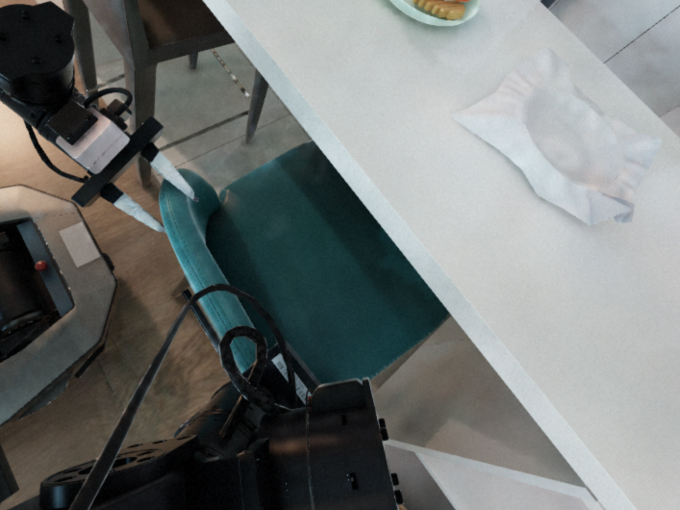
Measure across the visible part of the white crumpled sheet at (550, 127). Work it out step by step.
Real span ~ 23.7 cm
Edge pixels: (500, 85), (632, 195)
Span in the image = sqrt((632 - 500)**2 + (195 - 85)**2) = 172 px
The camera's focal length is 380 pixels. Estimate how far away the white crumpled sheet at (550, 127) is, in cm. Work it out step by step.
Distance = focal length * real span / span in the image = 380 * 23.7 / 172 = 52.4 cm
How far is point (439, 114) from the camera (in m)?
0.538
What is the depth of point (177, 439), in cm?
17.2
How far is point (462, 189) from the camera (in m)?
0.492
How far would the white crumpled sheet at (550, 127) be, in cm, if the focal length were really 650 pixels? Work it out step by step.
Distance = focal length * real span / span in the image = 650 * 23.7 / 172 = 89.6 cm
